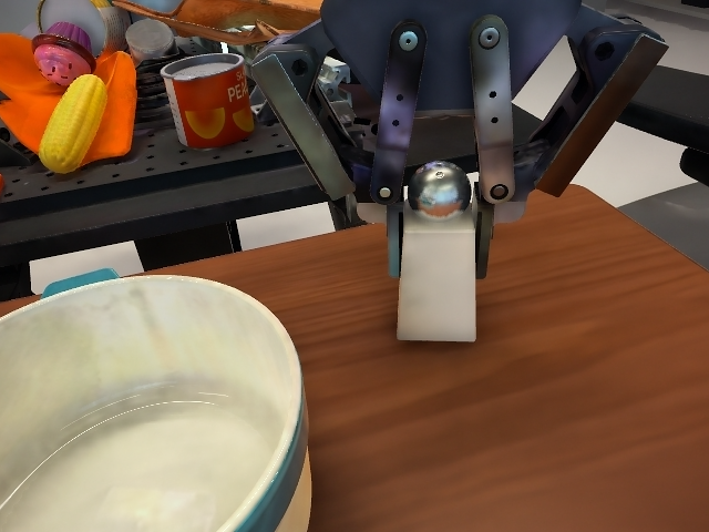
Is the salt cellar at (x=435, y=263) nearer to the camera than the yellow corn at (x=63, y=125), or the other way round?

The salt cellar.

Check whether the distance from the camera to the cupcake at (x=67, y=40) is below 64cm.

Yes.

Pixel (x=650, y=323) — depth?

25.5cm.

